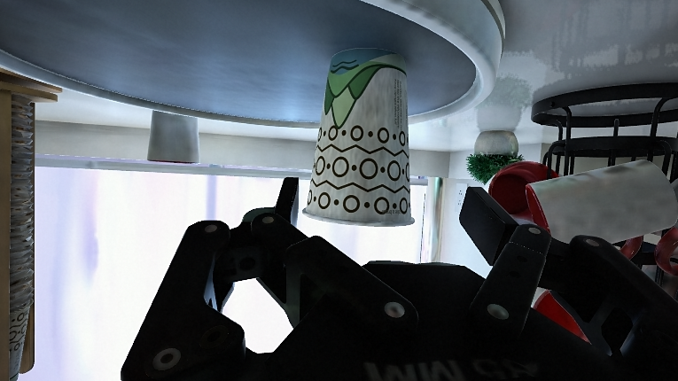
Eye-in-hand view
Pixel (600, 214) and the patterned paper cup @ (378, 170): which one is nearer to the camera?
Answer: patterned paper cup @ (378, 170)
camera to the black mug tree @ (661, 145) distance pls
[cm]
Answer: 35.1
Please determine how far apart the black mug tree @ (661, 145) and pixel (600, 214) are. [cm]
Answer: 13.6
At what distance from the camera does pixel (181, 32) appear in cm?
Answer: 21.0
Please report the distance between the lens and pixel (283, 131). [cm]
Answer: 91.1
